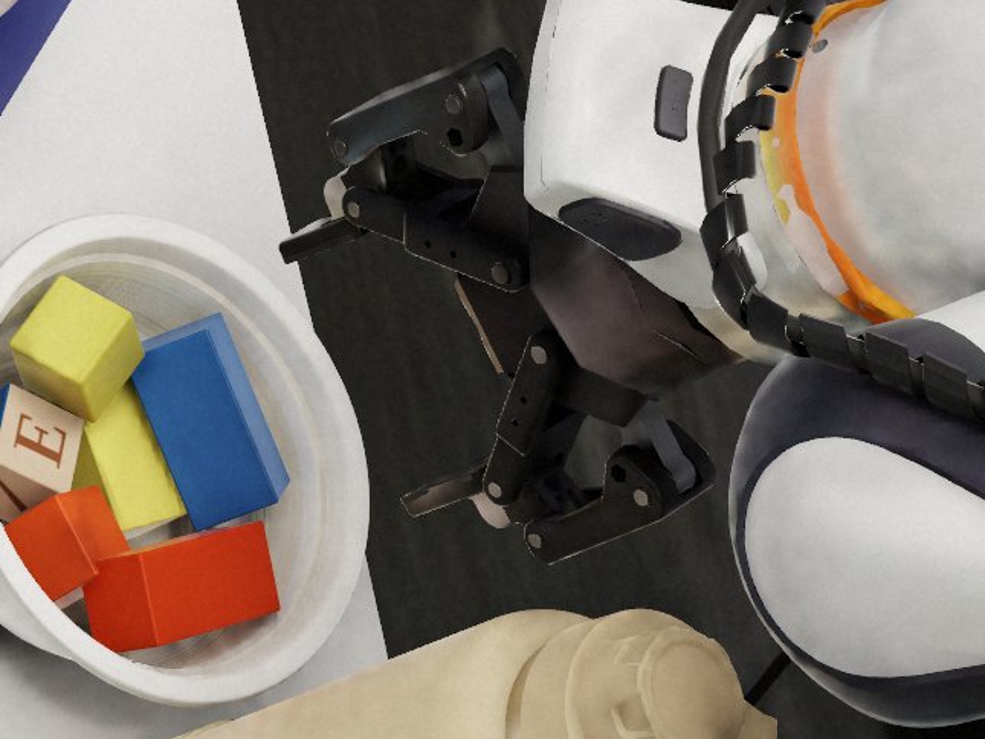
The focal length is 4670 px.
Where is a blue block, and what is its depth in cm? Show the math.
Position in the image: (214, 442)
Opposite edges: (169, 329), (245, 514)
Apparent size = sqrt((245 - 169)**2 + (514 - 329)**2) = 200 px
Real size ~ 6.3 cm
Distance from the camera = focal length * real size / apparent size = 4670 * 6.3 / 200 = 147.1 cm
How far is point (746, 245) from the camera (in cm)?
122.9
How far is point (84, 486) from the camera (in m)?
1.45
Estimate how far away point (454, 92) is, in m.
1.32
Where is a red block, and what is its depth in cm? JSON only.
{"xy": [142, 611], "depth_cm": 141.0}
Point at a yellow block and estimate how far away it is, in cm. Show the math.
Position in the image: (74, 371)
Opposite edges: (30, 314), (123, 383)
Apparent size = sqrt((123 - 30)**2 + (383 - 314)**2) = 116 px
Real size ~ 3.7 cm
Distance from the camera = focal length * real size / apparent size = 4670 * 3.7 / 116 = 149.0 cm
